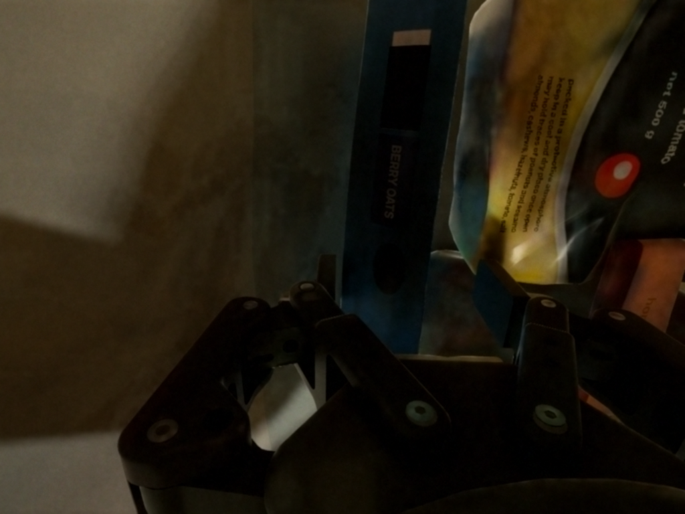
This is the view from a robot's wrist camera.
How far away does the spot at (482, 452) sit from the point where this was shot, in inches?
Answer: ~2.8 in
Quick one: depth of the spot at (143, 353), in inches?
Answer: ~4.2 in
What is the depth value of the spot at (312, 487), in inches?
Answer: ~2.5 in
Find the distance between the spot at (33, 124) and the camera. Give it in inches.
Answer: ~2.7 in
If I'm looking through this camera, how far away is the spot at (225, 278), in inches?
Answer: ~5.5 in
Please report the distance between the lens and the spot at (93, 371). Give it in inches.
Answer: ~3.6 in
Is the spot at (78, 279) less than 5 in away from where the picture was taken? (Y/N)
Answer: Y
